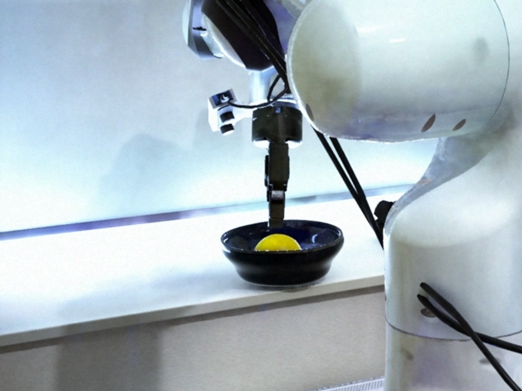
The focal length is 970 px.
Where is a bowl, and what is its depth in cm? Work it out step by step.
Location: (263, 265)
Opposite edges: (222, 252), (339, 252)
Size in the image = 339 − 222 = 117 px
True size ≈ 16.8 cm
Distance = focal length × true size / size in the image = 970 × 16.8 / 117 = 139.3 cm
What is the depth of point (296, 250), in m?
1.347
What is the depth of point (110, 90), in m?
1.631
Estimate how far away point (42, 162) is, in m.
1.610
